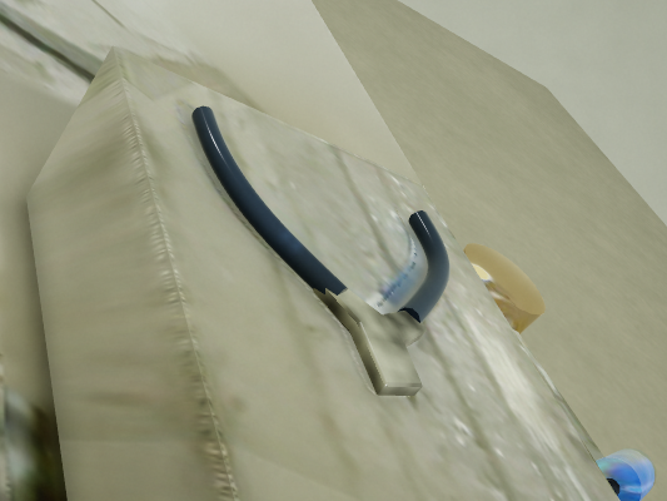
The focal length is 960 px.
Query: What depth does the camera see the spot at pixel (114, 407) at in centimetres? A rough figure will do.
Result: 29
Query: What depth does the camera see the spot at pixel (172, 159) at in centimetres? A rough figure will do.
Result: 33
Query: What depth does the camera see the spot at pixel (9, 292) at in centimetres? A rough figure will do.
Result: 36
